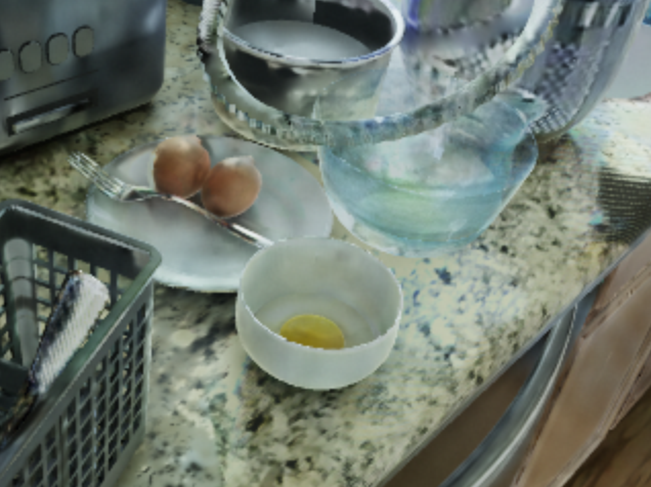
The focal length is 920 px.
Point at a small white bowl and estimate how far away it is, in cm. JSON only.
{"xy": [306, 289], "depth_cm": 65.5}
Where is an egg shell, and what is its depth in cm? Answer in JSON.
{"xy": [166, 166], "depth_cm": 69.5}
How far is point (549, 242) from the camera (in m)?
0.762
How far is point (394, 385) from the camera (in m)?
0.617
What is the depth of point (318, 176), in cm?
78.8
